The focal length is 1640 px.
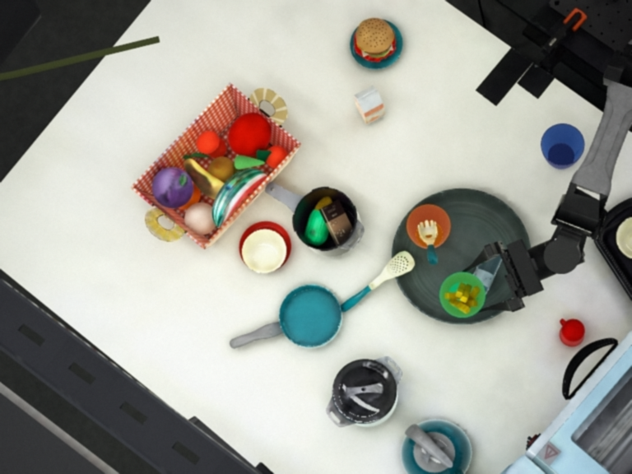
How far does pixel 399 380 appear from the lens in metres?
2.854

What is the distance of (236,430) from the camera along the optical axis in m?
2.947

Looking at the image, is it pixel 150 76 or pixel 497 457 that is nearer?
pixel 497 457

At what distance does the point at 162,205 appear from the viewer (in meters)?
2.953

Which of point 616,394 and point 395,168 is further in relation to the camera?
point 395,168

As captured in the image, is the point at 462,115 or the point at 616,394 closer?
the point at 616,394

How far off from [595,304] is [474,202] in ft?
0.931

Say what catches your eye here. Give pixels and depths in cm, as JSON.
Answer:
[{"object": "brown box", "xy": [337, 220], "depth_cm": 296.7}, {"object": "teal pan", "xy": [309, 316], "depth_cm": 297.5}, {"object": "utensil", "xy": [434, 230], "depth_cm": 296.5}, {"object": "light blue toaster oven", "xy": [541, 455], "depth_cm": 268.1}, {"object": "burger toy", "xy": [368, 35], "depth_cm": 300.9}]

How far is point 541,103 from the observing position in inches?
118.87

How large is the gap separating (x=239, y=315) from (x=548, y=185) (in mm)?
612

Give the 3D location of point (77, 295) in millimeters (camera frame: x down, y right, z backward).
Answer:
(107, -441, -3033)

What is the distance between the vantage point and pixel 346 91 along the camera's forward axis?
3.063 meters

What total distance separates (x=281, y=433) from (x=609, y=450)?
0.597 metres

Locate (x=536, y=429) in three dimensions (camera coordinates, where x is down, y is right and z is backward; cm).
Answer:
(34.0, 38.8, -289.2)

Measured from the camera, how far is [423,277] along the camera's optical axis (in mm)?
2964

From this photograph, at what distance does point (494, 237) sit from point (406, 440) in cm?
40.5

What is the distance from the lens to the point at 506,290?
294.3 centimetres

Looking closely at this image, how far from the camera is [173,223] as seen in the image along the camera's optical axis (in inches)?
115.71
